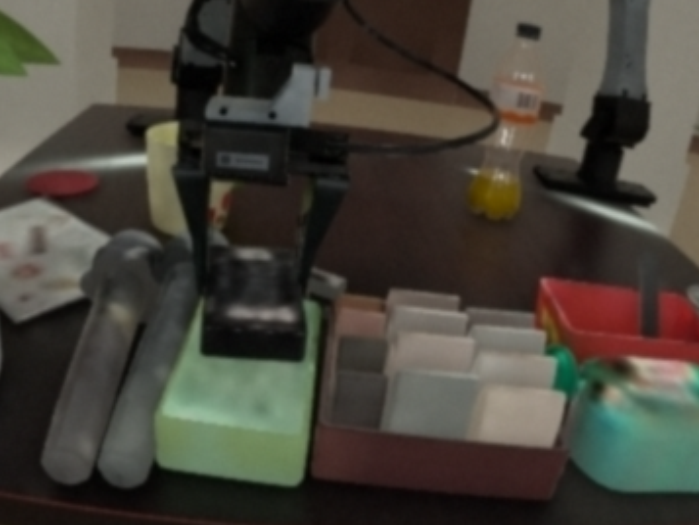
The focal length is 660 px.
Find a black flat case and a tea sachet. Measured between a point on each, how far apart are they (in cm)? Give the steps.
Black flat case: at (253, 316), depth ≈ 35.9 cm
Tea sachet: at (512, 410), depth ≈ 34.9 cm
Gap across the image ≈ 15.0 cm
Depth gap = 35.9 − 34.9 = 1.0 cm
Straight-line distance = √(gap across the image² + depth gap²) = √(15.0² + 1.0²) = 15.0 cm
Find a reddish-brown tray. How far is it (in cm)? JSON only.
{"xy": [339, 441], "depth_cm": 35.3}
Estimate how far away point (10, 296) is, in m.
0.484
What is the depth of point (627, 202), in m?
0.956
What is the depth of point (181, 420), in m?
0.342
